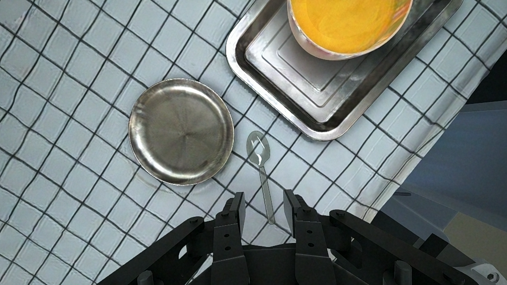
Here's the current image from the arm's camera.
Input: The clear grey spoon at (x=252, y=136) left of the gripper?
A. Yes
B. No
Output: A
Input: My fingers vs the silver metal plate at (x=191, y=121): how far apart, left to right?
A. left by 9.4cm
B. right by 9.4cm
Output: A
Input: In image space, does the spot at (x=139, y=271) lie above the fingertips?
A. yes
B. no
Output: B
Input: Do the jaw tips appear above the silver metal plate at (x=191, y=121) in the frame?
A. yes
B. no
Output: B
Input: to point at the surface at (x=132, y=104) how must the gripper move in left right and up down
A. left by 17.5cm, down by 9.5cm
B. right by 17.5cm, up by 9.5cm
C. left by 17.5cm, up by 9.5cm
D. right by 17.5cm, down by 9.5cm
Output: C
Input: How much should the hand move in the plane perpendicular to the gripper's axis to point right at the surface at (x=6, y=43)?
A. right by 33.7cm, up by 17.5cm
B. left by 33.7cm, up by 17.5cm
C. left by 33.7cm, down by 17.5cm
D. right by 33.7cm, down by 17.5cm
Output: B
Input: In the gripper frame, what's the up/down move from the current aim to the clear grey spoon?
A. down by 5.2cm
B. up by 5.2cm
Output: B
